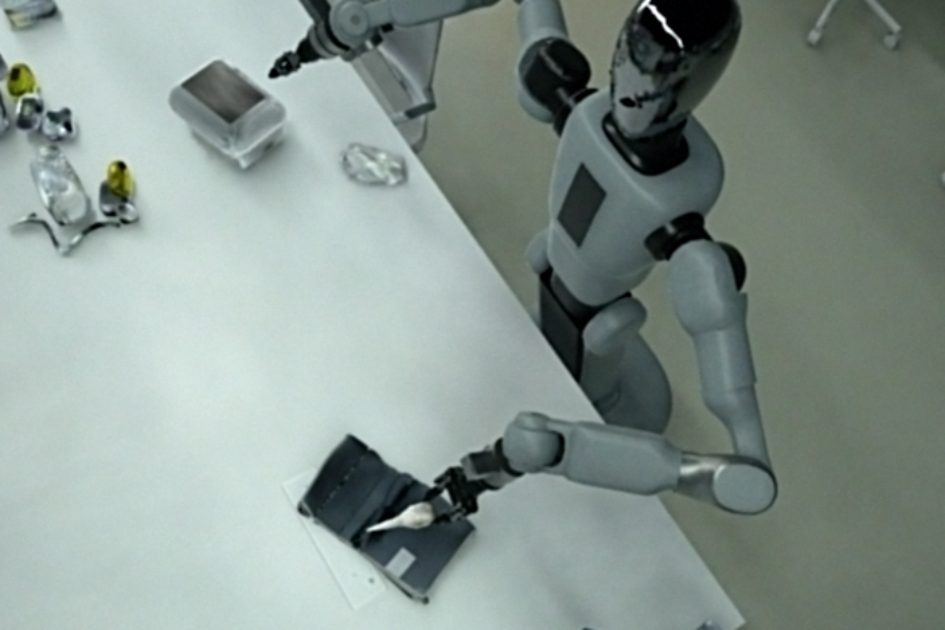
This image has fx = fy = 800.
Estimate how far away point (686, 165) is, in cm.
126.0
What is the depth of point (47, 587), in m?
1.466
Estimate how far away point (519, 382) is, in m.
1.745
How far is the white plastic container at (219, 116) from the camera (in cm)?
167.4
